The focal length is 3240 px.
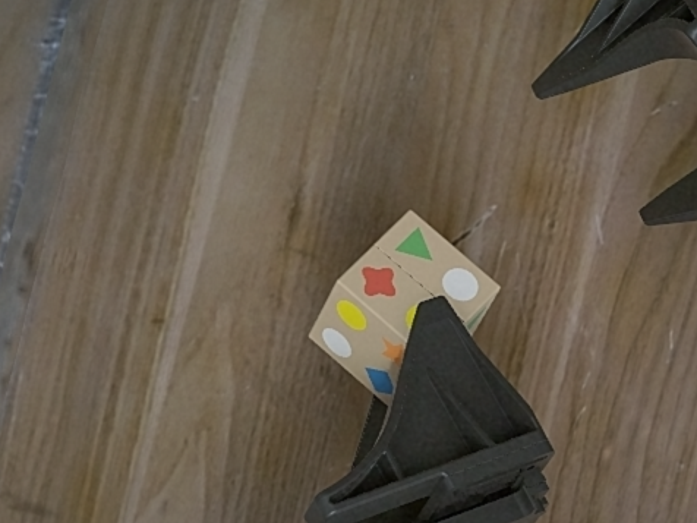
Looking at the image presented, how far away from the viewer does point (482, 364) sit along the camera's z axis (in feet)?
4.216

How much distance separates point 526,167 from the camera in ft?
4.832

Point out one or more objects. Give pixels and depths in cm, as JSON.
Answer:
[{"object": "puzzle cube", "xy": [365, 330], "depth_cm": 130.7}]

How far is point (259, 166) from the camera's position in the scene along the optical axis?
1486 mm

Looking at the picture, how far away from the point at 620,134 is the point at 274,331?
0.181 metres

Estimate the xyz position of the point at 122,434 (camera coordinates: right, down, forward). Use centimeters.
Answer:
(-10.3, 7.9, 147.4)

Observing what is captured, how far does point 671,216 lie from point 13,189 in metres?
0.326

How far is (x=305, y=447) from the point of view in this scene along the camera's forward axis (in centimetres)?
146.5

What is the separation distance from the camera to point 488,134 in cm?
147.7

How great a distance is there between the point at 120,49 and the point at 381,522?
30.3cm

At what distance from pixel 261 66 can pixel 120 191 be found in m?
0.086

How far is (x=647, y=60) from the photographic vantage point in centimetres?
127.8

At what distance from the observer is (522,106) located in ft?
4.846

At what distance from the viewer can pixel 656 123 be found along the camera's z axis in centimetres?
146.9

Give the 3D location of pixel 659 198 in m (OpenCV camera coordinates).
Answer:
(0.131, -0.026, 1.362)
